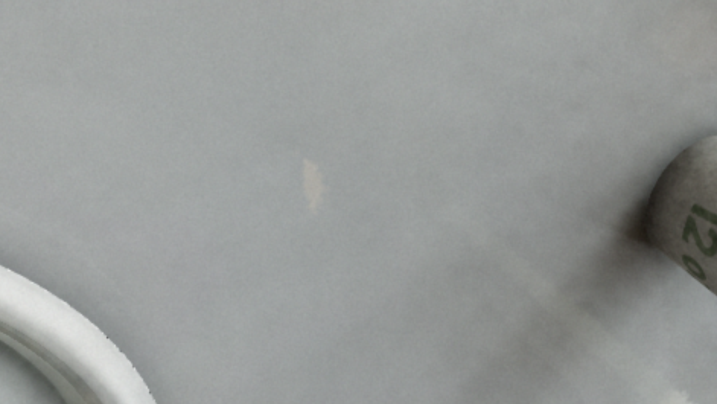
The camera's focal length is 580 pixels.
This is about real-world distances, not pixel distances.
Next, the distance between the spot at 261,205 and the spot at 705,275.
Looks like 7.1 inches.
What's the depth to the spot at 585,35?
Roughly 8.5 inches.
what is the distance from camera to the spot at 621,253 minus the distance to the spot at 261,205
2.6 inches behind.
